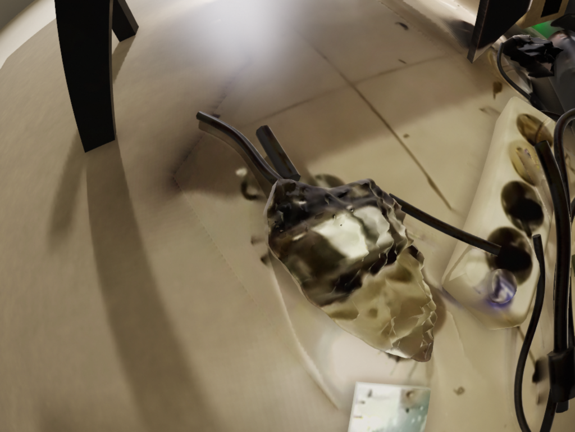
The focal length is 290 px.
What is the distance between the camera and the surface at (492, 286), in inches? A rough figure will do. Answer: 5 in
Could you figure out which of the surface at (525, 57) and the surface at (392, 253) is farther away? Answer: The surface at (525, 57)
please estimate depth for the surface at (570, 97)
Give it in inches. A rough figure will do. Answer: 7 in
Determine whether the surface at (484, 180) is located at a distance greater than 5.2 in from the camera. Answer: Yes
